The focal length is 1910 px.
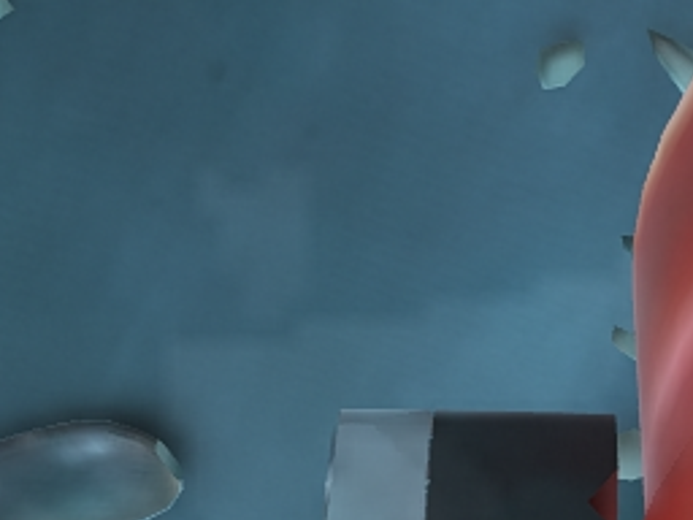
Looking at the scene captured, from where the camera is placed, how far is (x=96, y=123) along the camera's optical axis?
0.648ft

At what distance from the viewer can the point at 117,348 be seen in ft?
0.713

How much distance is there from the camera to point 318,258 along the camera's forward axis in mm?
206

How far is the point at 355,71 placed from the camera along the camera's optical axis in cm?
19.0

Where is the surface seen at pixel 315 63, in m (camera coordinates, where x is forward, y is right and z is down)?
(0.190, -0.003, -0.019)

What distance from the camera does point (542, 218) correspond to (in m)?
0.200

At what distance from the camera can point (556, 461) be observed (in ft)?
0.311

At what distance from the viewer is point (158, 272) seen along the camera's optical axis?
0.210 metres

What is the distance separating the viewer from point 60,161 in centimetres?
20.1

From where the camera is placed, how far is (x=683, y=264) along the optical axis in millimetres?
102
